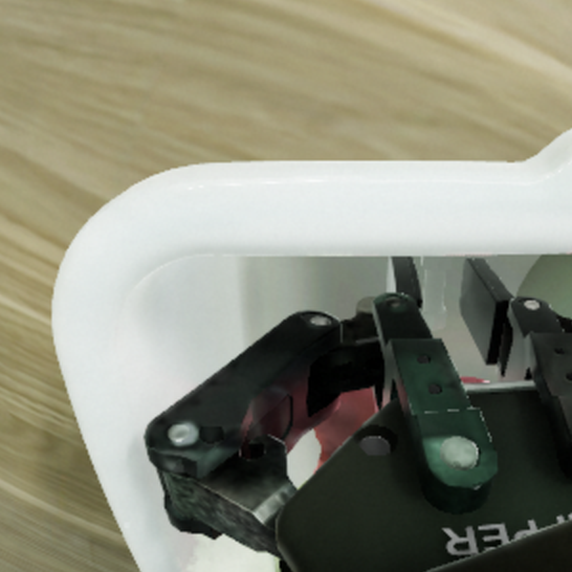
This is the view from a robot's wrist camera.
depth reading for point [368, 465]: 7.8 cm.
line length point [247, 77] to point [173, 111]: 3.0 cm.
3D dist point [56, 66] to point [71, 115]: 2.1 cm.
farther from lens, point [494, 66] or point [41, 303]: Point [41, 303].
point [41, 303]–point [368, 465] distance: 18.1 cm.
point [71, 115] distance to camera: 16.7 cm.
distance camera to point [56, 66]: 15.9 cm.
point [173, 111] depth value: 16.2 cm.
